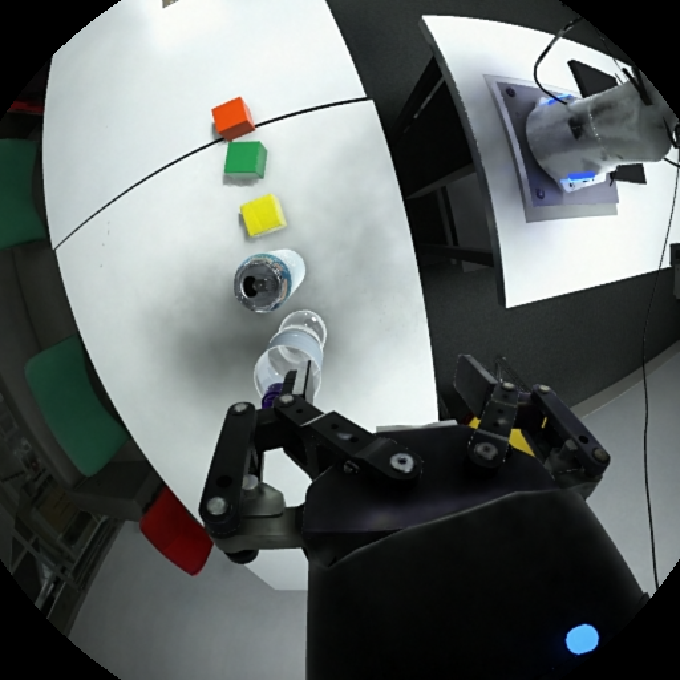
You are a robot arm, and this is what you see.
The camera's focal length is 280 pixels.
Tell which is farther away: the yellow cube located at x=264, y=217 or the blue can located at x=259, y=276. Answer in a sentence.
I'd go with the yellow cube.

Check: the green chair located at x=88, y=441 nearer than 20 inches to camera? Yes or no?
no

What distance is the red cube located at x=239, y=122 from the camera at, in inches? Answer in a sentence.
I'd say 11.9 inches.

